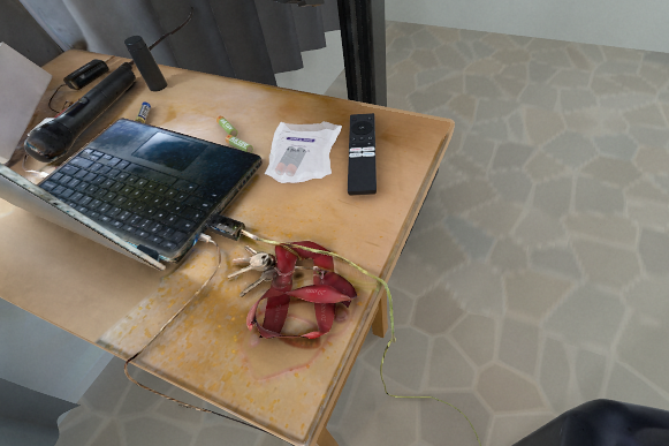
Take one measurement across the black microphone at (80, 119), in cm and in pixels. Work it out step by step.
Actual size ≈ 16.6 cm
Edge pixels: (30, 155), (109, 100)
Size in pixels = √((109 - 30)² + (155 - 100)²) = 96 px
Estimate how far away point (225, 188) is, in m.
0.53
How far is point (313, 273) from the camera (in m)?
0.45
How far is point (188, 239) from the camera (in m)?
0.48
